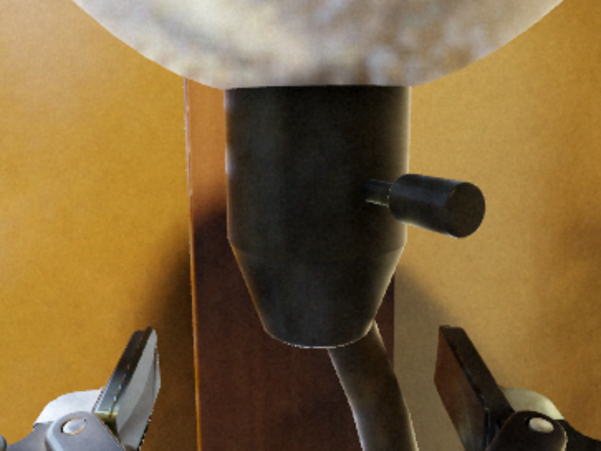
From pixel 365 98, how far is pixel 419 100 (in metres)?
0.421

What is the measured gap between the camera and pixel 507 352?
631 millimetres

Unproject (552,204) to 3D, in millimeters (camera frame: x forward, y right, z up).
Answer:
(630, 296, 26)

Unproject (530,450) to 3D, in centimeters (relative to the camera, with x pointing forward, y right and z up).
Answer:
(11.2, 4.7, -4.5)

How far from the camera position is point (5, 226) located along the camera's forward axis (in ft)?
1.135

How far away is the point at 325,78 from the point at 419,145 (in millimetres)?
431

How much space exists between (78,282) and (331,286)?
0.310 metres

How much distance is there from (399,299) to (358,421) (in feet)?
1.286

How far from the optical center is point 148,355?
0.491 ft

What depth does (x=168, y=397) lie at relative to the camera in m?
0.426

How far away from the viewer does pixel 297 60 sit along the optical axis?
9.4 cm

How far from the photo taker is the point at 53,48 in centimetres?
34.1

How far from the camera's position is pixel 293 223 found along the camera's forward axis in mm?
113

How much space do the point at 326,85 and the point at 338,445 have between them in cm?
46.9

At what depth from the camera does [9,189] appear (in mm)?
343

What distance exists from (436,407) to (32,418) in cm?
40.3

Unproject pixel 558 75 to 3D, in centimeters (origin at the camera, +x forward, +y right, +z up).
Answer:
(60.1, 29.4, 17.3)

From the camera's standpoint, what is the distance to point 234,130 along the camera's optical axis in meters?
0.119
